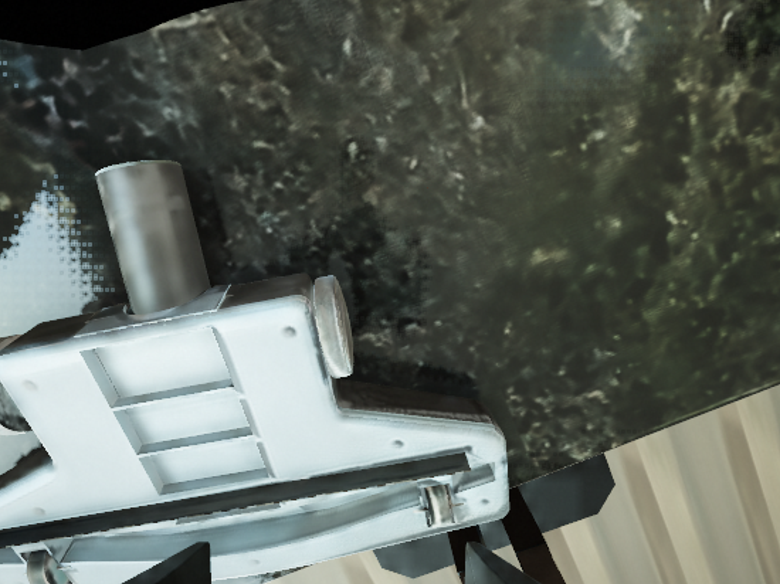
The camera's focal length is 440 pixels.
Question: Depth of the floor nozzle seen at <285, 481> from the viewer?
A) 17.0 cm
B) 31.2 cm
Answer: A) 17.0 cm

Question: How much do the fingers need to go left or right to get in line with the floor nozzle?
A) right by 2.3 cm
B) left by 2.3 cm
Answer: B) left by 2.3 cm

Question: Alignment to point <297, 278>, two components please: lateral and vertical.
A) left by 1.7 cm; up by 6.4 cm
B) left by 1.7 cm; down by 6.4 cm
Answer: A) left by 1.7 cm; up by 6.4 cm

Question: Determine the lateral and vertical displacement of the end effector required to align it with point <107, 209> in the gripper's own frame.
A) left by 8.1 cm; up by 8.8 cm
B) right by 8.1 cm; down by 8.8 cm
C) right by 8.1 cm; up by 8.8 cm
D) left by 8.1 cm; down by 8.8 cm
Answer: A) left by 8.1 cm; up by 8.8 cm

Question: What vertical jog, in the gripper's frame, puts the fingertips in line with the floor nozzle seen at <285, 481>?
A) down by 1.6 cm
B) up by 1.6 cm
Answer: A) down by 1.6 cm

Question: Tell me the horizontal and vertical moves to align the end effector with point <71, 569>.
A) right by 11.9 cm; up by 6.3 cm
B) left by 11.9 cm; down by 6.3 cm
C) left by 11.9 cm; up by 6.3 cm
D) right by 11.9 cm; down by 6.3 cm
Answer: B) left by 11.9 cm; down by 6.3 cm

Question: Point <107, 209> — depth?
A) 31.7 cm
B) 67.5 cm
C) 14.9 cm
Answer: C) 14.9 cm

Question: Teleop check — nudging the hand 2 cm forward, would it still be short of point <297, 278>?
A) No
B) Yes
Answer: B) Yes

